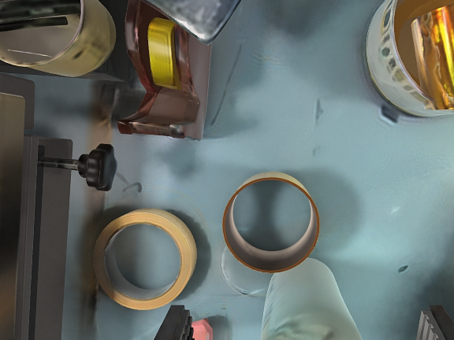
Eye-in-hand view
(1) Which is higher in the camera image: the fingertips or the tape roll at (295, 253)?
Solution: the tape roll at (295, 253)
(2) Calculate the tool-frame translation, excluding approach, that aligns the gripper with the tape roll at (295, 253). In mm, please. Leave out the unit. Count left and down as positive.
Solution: -6, 106
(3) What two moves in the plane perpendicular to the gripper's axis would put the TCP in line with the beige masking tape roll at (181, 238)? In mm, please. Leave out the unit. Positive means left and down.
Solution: 107, 95
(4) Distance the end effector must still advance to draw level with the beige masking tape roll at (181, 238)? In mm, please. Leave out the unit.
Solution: 201
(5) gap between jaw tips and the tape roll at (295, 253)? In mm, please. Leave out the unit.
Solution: 217
